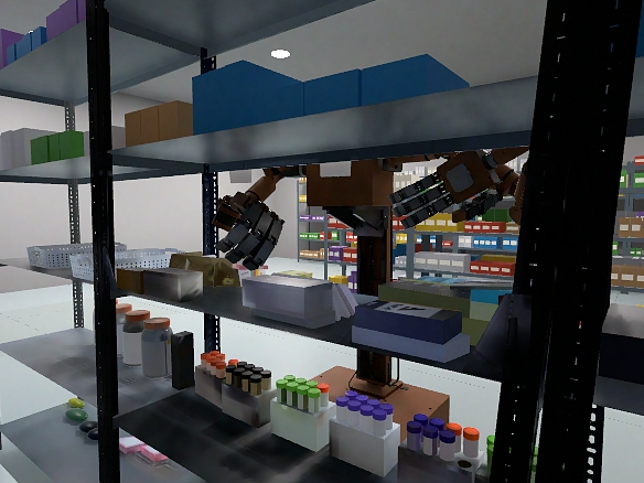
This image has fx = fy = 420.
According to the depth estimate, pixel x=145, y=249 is 1.7 m from the camera.
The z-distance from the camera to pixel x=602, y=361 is 0.6 m.
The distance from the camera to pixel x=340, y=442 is 1.0 m.
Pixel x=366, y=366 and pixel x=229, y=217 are 1.0 m apart.
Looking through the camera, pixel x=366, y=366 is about 1.9 m away.
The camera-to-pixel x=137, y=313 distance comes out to 1.7 m.
